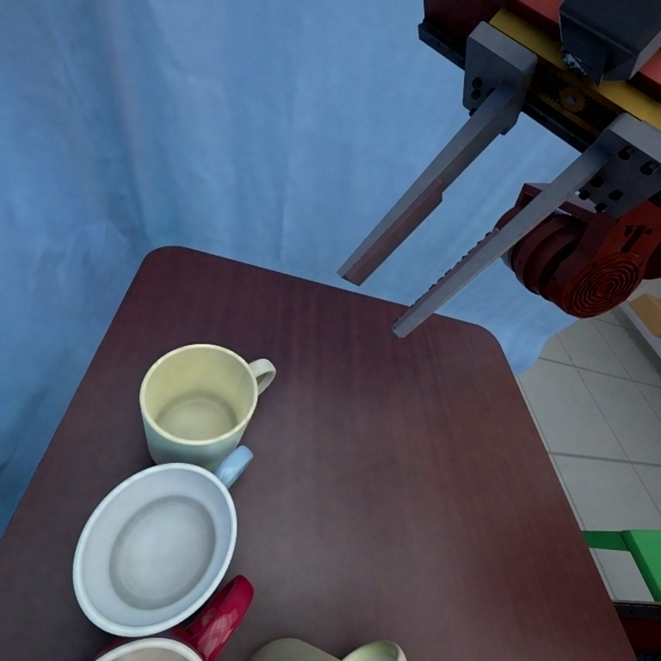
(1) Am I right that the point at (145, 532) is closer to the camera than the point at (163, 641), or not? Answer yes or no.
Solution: no
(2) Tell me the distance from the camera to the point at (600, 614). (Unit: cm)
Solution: 35.1
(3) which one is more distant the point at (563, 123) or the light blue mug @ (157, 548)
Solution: light blue mug @ (157, 548)
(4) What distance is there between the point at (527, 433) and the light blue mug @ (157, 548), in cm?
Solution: 49.1
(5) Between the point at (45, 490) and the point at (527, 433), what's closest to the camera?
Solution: point at (45, 490)
